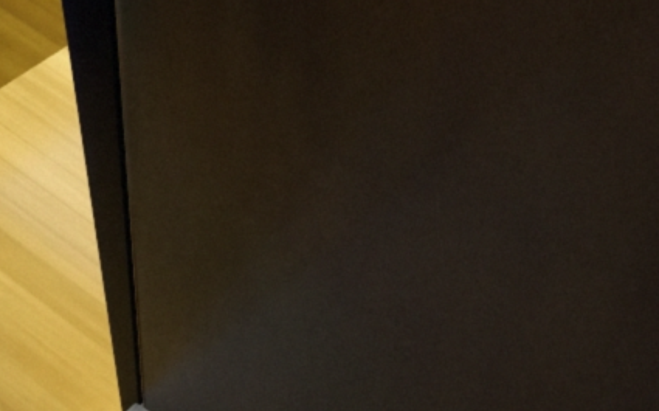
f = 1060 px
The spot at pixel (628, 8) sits 30.3 cm from the camera.
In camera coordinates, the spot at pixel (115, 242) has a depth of 59.6 cm.
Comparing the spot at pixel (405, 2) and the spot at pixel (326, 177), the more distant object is the spot at pixel (326, 177).
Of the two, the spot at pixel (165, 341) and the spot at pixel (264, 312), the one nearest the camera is the spot at pixel (264, 312).
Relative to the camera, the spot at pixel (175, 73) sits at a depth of 46.3 cm.
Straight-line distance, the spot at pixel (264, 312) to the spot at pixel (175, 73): 14.0 cm.
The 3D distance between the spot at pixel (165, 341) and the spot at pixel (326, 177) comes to 23.7 cm.
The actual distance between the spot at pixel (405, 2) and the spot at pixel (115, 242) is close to 29.4 cm.
